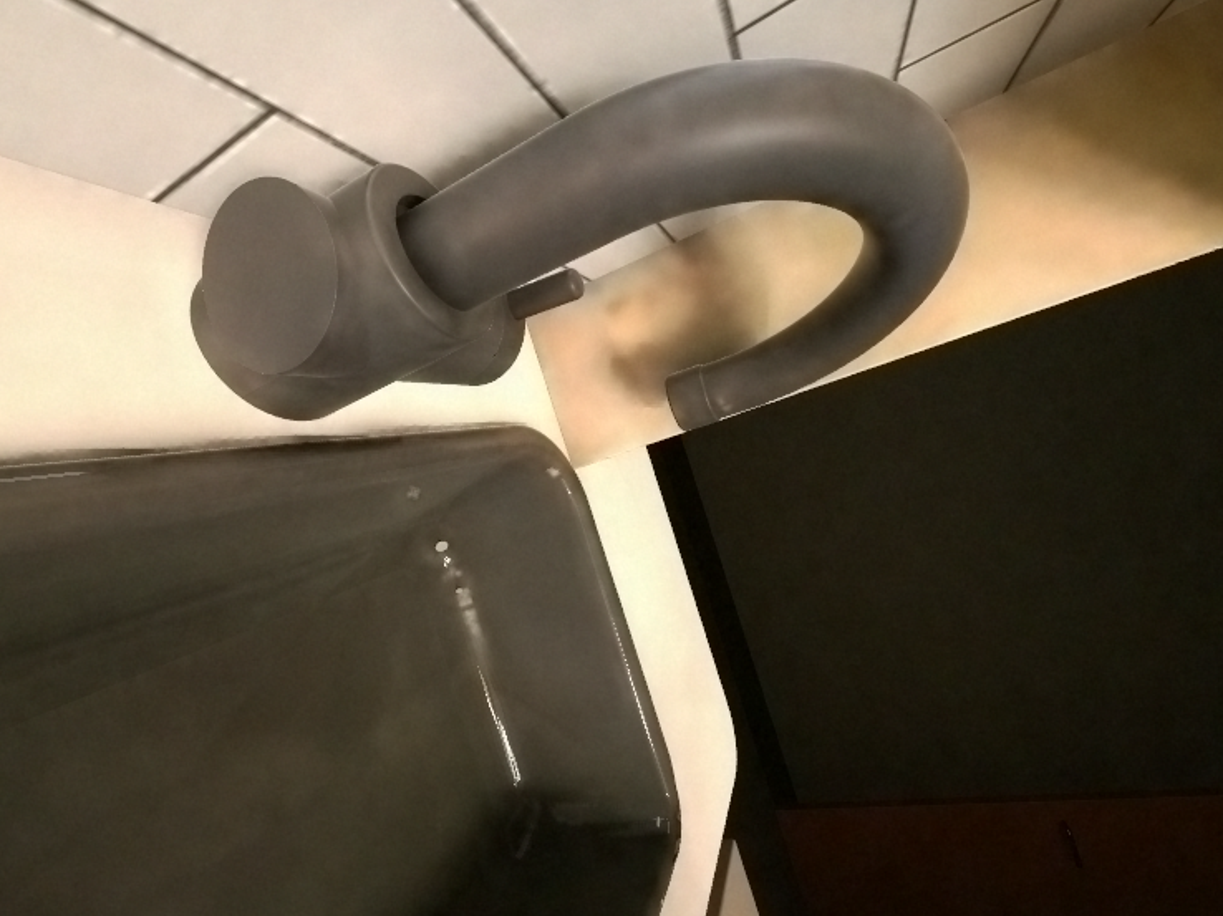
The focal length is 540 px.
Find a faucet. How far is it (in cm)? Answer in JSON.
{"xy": [292, 347], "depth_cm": 9.2}
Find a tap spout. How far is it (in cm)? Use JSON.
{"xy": [506, 221], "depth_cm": 8.8}
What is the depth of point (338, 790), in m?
0.17
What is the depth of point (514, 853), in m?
0.21
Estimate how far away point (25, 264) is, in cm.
8.5
